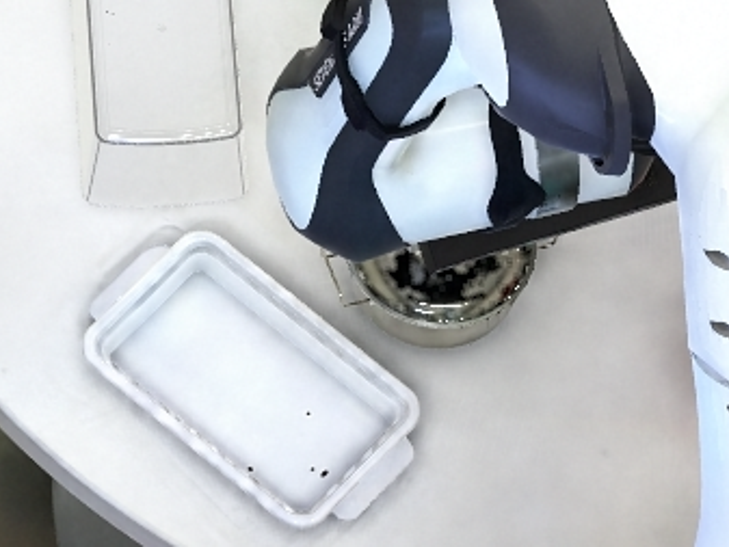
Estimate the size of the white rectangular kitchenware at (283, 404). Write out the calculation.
True span ≈ 18.1 cm
Opposite edges: (121, 272), (386, 488)
Span in the image = √((386 − 121)² + (488 − 272)²) = 342 px
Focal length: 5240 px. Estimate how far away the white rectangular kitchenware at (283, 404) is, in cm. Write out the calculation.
Depth = focal length × true span / span in the image = 5240 × 18.1 / 342 = 277.3 cm
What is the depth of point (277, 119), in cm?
239.3
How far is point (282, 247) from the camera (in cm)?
275.9
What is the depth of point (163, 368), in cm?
271.9
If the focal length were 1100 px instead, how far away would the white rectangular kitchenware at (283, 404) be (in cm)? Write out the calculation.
Depth = focal length × true span / span in the image = 1100 × 18.1 / 342 = 58.2 cm
